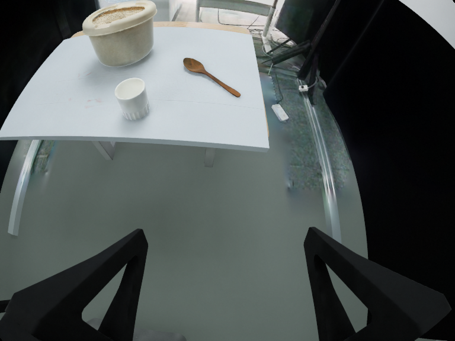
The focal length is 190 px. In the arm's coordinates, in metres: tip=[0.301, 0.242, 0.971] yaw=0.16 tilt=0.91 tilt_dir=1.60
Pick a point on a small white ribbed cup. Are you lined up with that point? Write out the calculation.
Small white ribbed cup: at (135, 91)
Where the gripper would land, going straight down: (198, 250)
Gap right in the picture ≈ -0.168 m
Gap up in the picture ≈ 0.297 m
Picture right, in the arm's axes = (cos(yaw), sin(yaw)) = (cos(0.16), sin(0.16)) = (0.987, 0.159)
Picture up, in the arm's axes = (-sin(yaw), cos(yaw)) = (-0.159, 0.987)
Move = gap right × picture right + gap up × picture up = -0.168 × (0.987, 0.159) + 0.297 × (-0.159, 0.987) = (-0.213, 0.266) m
New position = tip + move = (0.301, 0.242) + (-0.213, 0.266) = (0.088, 0.508) m
Distance to move = √((-0.213)² + 0.266²) = 0.341 m
Lined up (within 0.02 m)? 0.341 ≥ 0.02, so no
